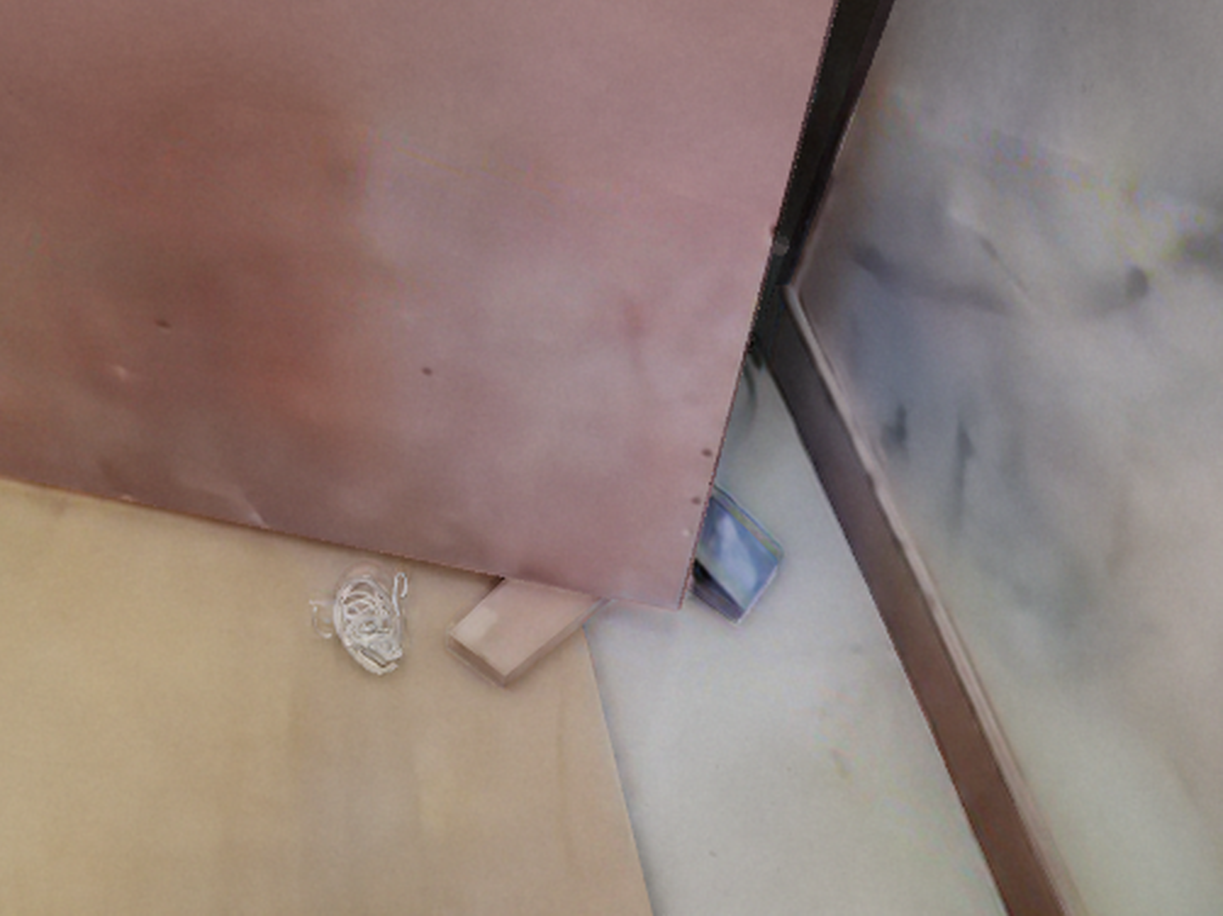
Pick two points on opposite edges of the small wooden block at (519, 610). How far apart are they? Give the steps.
Physical span: about 6.4 cm
Opposite edges: (498, 584), (551, 650)
Apparent span = sqrt((551 - 498)^2 + (650 - 584)^2) = 85 px
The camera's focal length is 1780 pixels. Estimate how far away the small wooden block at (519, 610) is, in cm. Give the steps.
Distance from the camera = focal length * physical span / apparent span = 1780 * 6.4 / 85 = 134.0 cm
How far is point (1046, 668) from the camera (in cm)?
117.8
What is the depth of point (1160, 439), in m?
1.053
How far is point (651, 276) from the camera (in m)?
1.112
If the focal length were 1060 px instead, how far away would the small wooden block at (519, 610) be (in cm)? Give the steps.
Distance from the camera = focal length * physical span / apparent span = 1060 * 6.4 / 85 = 79.8 cm
